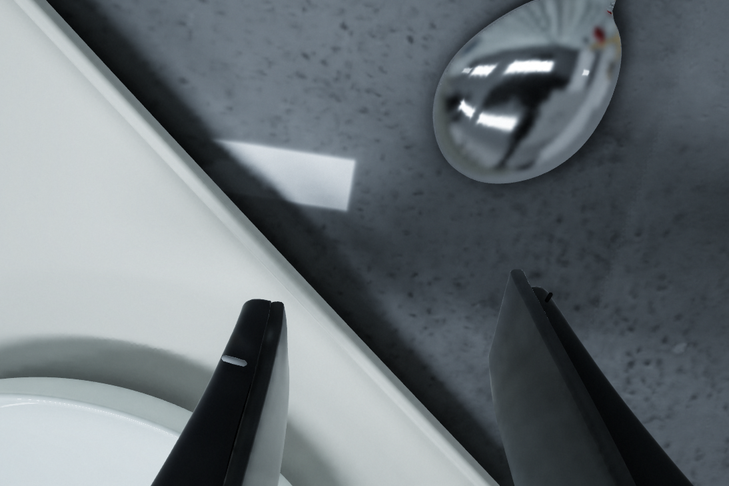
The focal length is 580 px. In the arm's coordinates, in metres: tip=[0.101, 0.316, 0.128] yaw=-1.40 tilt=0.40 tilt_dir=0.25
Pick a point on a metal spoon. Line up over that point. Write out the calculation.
Metal spoon: pixel (568, 53)
Going straight down, the gripper lands at: (381, 211)
Gap right in the picture ≈ 0.039 m
Gap up in the picture ≈ 0.042 m
Picture right, in the arm's axes = (cos(yaw), sin(yaw)) = (cos(-1.40), sin(-1.40)) = (0.170, -0.985)
Picture up, in the arm's axes = (-sin(yaw), cos(yaw)) = (0.985, 0.170)
Move = gap right · picture right + gap up · picture up = 0.039 · (0.170, -0.985) + 0.042 · (0.985, 0.170) = (0.048, -0.031) m
Target = tip + move = (0.101, 0.316) + (0.048, -0.031) = (0.149, 0.285) m
Distance to move = √(0.048² + (-0.031)²) = 0.057 m
Lined up already (within 0.02 m)? 0.057 ≥ 0.02, so no
